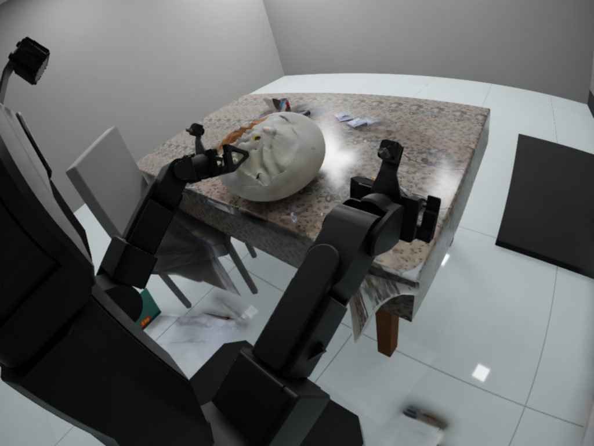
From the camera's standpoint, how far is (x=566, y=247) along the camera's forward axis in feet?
3.560

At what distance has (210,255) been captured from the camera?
3.742ft

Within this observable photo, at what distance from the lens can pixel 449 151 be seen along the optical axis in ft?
2.599

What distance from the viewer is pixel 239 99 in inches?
70.50

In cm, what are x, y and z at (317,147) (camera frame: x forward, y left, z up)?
(74.9, -5.1, 19.3)

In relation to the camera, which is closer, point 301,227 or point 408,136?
point 301,227

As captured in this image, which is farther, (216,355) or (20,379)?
(216,355)

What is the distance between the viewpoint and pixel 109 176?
1038 mm

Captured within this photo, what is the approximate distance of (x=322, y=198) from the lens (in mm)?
767

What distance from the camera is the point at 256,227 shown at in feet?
2.716

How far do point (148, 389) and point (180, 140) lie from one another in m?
1.510

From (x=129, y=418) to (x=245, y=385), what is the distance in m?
0.157

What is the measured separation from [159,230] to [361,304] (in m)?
0.467

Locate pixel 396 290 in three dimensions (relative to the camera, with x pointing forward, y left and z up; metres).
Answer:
(0.558, -0.197, -0.132)

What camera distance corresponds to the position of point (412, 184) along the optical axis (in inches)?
28.31

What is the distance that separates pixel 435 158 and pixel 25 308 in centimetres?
89.2

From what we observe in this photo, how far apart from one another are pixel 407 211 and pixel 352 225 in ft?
0.344

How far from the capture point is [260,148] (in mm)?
723

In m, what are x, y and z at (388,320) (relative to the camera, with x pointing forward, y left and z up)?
(0.869, -0.287, -0.303)

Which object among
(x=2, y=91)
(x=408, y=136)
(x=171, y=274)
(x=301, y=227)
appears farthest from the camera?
(x=171, y=274)

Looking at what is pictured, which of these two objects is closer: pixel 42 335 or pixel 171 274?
pixel 42 335

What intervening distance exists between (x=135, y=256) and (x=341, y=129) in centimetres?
82.0

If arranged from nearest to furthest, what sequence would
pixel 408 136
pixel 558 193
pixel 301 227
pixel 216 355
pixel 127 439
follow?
pixel 127 439, pixel 301 227, pixel 408 136, pixel 216 355, pixel 558 193
